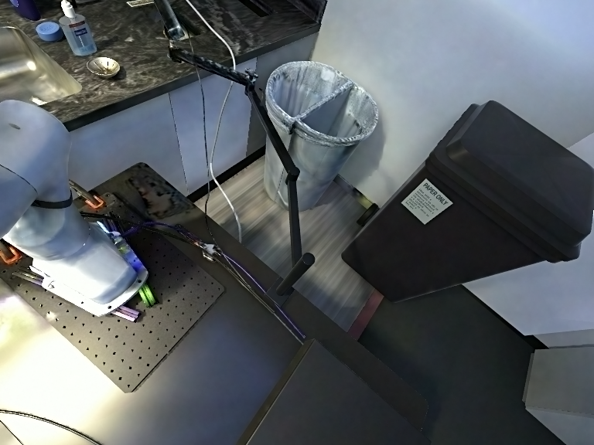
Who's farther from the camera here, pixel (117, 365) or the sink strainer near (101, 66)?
the sink strainer near (101, 66)
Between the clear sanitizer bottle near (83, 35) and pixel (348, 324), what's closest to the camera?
the clear sanitizer bottle near (83, 35)
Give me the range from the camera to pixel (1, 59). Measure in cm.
92.0cm
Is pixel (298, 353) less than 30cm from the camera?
no
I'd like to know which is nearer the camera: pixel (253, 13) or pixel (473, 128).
pixel (473, 128)
